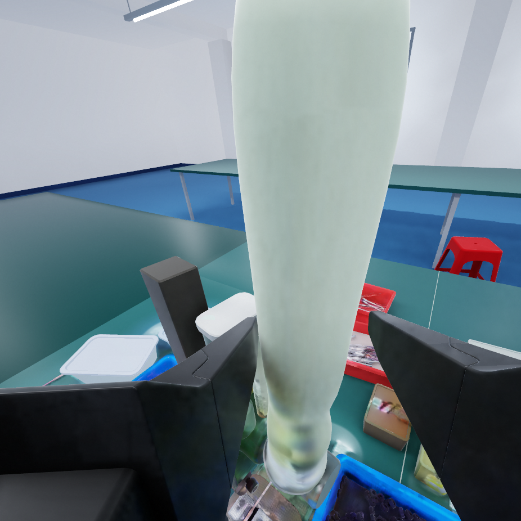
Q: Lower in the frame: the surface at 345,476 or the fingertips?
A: the surface at 345,476
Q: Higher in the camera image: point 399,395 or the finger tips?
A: the finger tips
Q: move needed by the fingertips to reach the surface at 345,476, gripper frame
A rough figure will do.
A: right 9 cm / down 37 cm / forward 18 cm
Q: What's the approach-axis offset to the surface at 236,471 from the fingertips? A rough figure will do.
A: 5 cm
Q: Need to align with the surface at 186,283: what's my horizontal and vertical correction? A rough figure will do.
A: left 6 cm / up 1 cm
